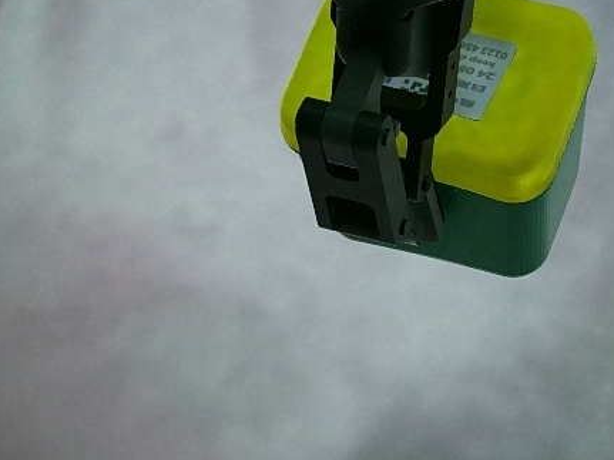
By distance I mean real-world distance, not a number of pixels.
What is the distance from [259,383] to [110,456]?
0.06 meters

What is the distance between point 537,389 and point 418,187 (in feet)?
0.61

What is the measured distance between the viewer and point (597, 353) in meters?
0.98

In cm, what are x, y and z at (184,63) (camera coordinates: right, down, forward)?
(-4.7, -6.5, 106.6)

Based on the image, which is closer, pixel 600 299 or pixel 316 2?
pixel 600 299

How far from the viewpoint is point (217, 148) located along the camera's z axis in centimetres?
104.2

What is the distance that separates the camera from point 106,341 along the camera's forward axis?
1.00m

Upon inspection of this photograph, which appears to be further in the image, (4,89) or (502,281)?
(4,89)

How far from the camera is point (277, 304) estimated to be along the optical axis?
1002mm

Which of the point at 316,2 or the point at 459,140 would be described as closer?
the point at 459,140

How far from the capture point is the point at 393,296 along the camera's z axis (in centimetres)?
99.8

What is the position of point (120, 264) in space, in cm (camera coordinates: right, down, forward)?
(-6.9, 1.3, 101.8)

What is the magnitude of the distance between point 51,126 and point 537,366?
0.708 ft

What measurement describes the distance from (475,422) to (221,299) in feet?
0.35

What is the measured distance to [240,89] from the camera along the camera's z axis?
3.465 ft

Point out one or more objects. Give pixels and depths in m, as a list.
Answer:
- green box (490, 241): 0.853 m

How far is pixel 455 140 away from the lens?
2.686ft

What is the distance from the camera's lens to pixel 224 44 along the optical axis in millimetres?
1069
